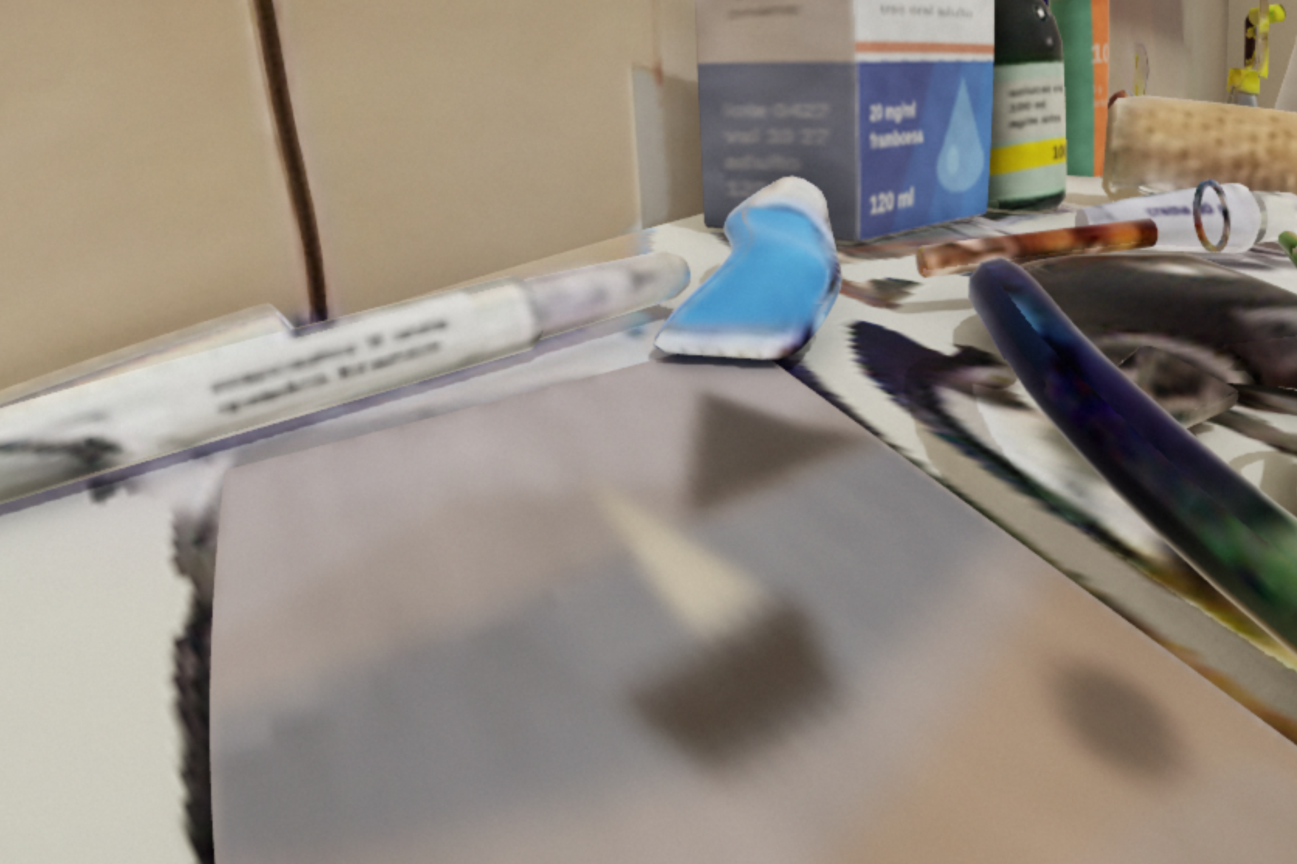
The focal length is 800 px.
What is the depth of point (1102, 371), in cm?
7.6
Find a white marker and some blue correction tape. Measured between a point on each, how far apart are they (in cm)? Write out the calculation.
White marker: at (148, 411), depth ≈ 9.3 cm
Blue correction tape: at (768, 236), depth ≈ 14.4 cm
Offset across the image ≈ 9.4 cm
Depth offset = 14.4 − 9.3 = 5.1 cm
Distance = √(offset across the image² + depth offset²) = √(9.4² + 5.1²) = 10.7 cm
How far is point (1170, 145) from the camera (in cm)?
22.2
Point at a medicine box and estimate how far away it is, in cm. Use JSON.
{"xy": [823, 90], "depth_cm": 19.3}
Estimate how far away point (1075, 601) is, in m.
0.069
